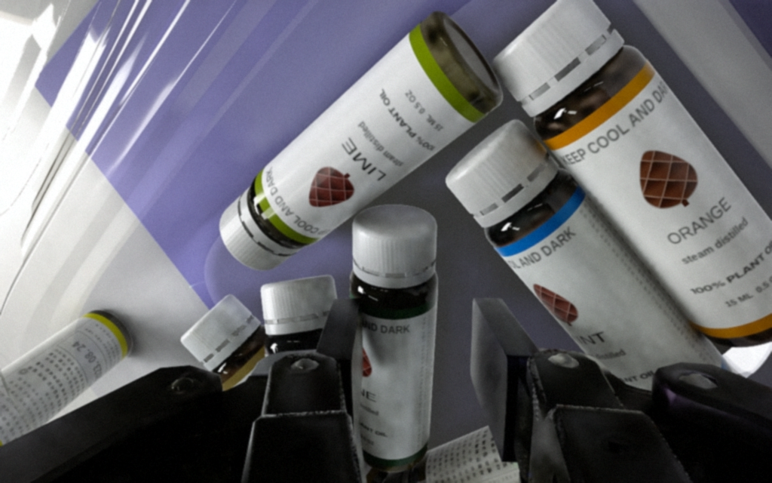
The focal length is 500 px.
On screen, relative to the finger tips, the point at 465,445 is lower.
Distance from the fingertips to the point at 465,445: 4.5 centimetres.
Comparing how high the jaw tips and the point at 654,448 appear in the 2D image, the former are higher.
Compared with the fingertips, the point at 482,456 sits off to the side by 2.0 centimetres to the right.
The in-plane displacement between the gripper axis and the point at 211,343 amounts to 6.1 centimetres to the left and 1.1 centimetres down.
